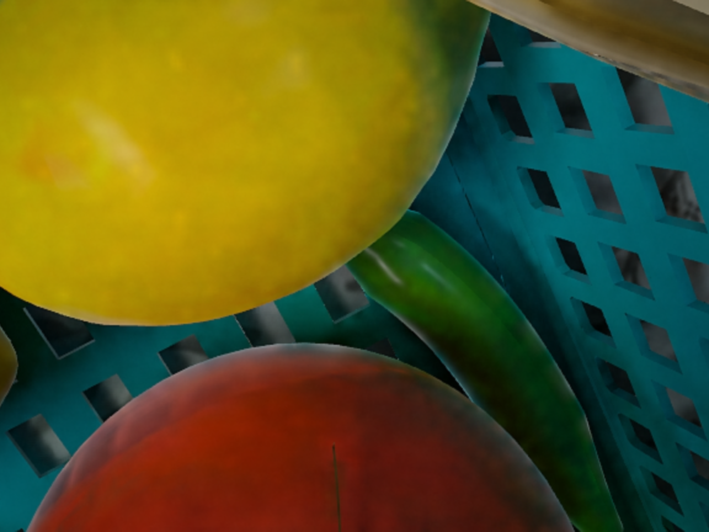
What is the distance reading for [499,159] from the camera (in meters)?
0.13

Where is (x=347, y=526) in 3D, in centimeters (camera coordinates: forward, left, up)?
(8.4, 0.1, -2.6)

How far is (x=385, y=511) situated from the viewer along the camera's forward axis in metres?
0.09

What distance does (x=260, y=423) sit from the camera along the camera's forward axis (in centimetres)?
9.2

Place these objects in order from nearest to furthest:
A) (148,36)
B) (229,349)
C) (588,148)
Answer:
(148,36)
(588,148)
(229,349)

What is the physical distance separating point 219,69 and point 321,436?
0.04 meters

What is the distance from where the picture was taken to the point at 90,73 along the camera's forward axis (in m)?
0.07

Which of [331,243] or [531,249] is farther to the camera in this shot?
[531,249]

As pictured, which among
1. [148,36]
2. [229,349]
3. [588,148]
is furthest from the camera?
[229,349]

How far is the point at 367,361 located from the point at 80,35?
0.176ft

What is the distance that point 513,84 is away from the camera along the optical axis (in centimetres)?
11.6

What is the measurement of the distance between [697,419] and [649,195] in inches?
3.13

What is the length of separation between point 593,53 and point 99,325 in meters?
0.11

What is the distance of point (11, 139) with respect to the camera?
0.08 metres

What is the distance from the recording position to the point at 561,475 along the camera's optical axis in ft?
0.46

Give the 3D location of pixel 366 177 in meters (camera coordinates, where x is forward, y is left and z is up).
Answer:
(0.082, -0.001, 0.009)

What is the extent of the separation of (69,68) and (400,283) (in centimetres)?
6.2

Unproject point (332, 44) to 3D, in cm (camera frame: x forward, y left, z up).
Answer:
(7.6, 0.2, 2.0)

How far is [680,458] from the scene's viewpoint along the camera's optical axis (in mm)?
135

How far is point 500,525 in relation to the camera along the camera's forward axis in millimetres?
90

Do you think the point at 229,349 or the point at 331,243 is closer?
the point at 331,243

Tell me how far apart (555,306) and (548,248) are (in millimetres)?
14
